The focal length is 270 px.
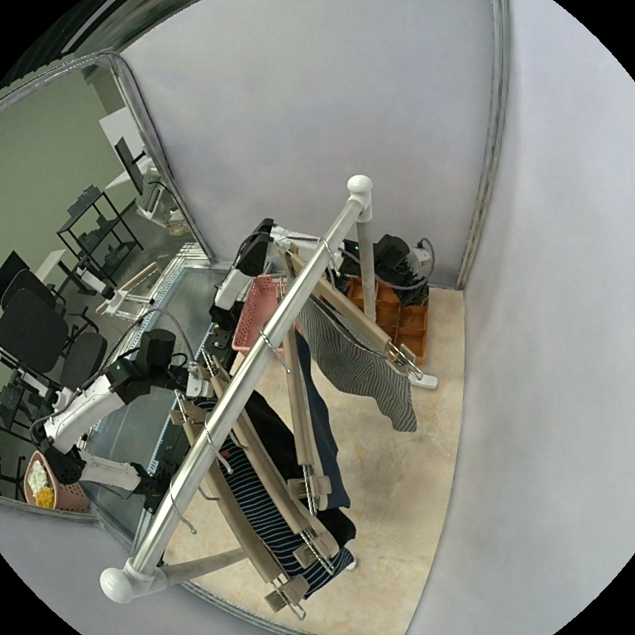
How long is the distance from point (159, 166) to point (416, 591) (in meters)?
1.486

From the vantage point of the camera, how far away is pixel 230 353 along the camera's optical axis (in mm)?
888

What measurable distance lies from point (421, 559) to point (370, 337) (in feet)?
1.955

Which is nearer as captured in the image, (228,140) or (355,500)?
(355,500)

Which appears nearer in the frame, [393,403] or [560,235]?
[560,235]

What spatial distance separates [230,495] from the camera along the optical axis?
0.226m

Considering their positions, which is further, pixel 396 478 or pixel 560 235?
pixel 396 478

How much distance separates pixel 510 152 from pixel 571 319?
39.5cm

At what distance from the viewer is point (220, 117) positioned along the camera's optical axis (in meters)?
0.599

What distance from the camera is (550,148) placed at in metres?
0.236

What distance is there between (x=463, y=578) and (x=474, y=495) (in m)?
0.170

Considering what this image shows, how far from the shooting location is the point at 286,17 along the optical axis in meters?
0.336

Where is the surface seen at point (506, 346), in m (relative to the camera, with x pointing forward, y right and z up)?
(0.427, 0.356, -0.054)

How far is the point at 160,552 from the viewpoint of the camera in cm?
12.6

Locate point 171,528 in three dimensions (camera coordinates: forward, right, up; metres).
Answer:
(0.137, -0.107, -0.155)

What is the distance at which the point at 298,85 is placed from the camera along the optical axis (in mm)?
491

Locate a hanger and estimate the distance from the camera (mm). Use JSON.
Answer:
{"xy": [378, 337], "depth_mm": 288}

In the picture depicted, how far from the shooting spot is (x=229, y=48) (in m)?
0.413
